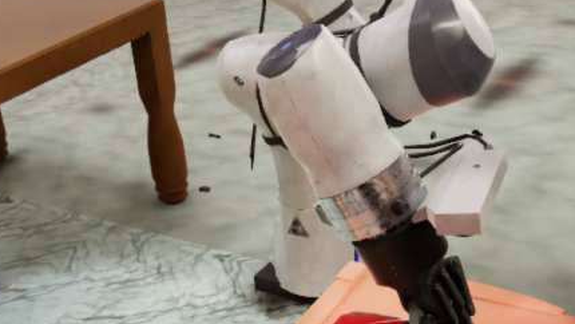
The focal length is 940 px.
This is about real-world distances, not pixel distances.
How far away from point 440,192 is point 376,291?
0.272 meters

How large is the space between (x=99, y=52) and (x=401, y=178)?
83.8 cm

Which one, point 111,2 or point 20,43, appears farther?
point 111,2

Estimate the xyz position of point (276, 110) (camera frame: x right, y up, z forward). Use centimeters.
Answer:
(-1.0, 4.4, 80.4)

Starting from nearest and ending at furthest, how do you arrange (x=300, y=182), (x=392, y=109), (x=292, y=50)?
(x=292, y=50)
(x=392, y=109)
(x=300, y=182)

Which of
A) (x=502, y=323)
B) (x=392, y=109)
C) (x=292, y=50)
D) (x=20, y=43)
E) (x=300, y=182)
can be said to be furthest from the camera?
(x=20, y=43)

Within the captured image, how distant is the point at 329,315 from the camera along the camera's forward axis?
101.4 cm

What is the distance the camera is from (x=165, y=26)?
165.2cm

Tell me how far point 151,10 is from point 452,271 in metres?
0.891

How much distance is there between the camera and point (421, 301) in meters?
0.827

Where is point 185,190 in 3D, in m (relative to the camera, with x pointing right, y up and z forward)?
(-0.194, -0.054, 1.776)

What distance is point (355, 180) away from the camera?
0.799 meters

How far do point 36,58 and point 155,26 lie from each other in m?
0.282

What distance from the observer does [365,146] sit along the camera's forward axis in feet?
2.623

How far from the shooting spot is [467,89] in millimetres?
834

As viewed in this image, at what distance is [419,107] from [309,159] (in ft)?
0.391

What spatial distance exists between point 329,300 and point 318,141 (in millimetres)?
294

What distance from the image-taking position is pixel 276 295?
1462mm

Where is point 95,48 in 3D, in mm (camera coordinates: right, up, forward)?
(-310, 183, 1510)

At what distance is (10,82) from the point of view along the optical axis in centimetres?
136.5

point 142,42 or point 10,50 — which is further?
point 142,42

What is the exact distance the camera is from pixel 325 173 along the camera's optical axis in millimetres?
809
